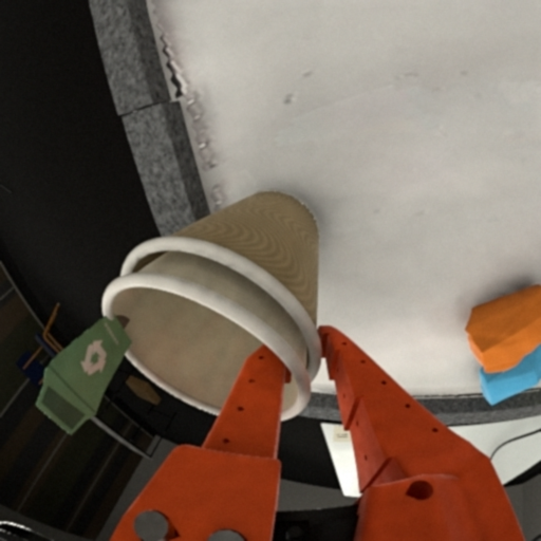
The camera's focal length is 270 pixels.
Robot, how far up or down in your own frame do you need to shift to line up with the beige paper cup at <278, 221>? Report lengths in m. Up by 0.034 m.
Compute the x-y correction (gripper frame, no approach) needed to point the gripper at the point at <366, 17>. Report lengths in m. Right by 0.042 m and up by 0.132 m.
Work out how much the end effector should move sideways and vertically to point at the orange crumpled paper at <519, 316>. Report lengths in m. Right by 0.141 m and down by 0.008 m.
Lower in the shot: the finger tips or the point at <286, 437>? The point at <286, 437>.
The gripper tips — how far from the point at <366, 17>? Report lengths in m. 0.145 m.
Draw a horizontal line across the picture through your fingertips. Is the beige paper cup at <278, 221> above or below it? Above.
